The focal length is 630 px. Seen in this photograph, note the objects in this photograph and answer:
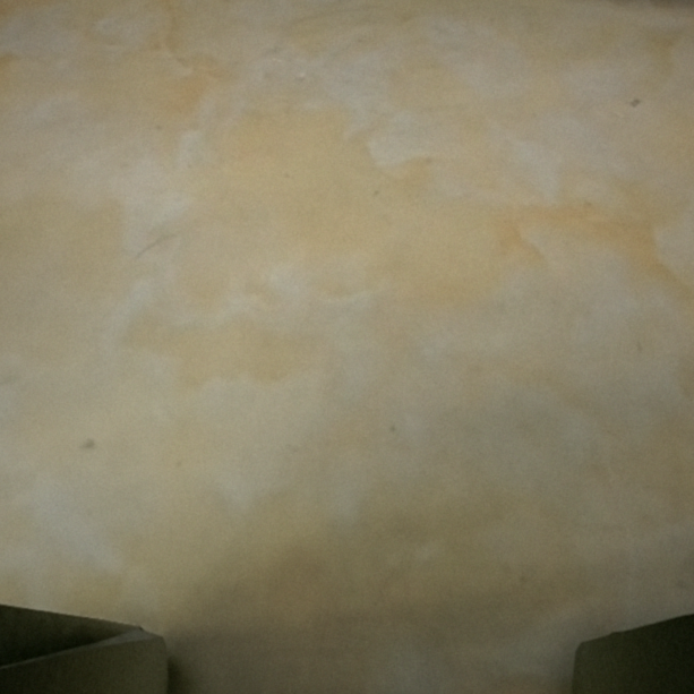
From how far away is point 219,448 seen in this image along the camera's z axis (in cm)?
11.8

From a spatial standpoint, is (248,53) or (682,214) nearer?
(682,214)

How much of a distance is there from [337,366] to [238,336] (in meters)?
0.022

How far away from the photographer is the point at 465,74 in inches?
6.90

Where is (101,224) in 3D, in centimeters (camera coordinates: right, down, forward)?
(-5.7, -2.9, 14.6)

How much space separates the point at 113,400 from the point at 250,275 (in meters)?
0.039

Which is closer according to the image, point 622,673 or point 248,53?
point 622,673

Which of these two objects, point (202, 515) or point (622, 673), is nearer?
point (622, 673)

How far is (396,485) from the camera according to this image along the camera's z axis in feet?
0.377

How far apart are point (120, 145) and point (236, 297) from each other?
0.190 feet

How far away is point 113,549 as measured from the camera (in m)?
0.108

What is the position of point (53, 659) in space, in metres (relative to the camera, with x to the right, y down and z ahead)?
(-0.027, 0.029, 0.058)

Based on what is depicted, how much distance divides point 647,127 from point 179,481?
14.5cm

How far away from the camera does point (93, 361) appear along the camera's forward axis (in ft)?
0.418

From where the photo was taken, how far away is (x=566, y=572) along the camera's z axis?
107mm

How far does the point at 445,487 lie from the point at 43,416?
0.256 ft

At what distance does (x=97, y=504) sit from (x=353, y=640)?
2.01 inches

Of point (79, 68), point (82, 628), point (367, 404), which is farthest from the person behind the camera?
point (79, 68)

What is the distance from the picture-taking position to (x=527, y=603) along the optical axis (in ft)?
0.343

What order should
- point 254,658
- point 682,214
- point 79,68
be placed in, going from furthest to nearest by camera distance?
point 79,68
point 682,214
point 254,658

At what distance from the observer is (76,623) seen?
7.0cm

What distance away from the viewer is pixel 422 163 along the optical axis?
15.7 centimetres

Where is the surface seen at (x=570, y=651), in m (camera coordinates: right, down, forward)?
(0.036, 0.049, 0.101)
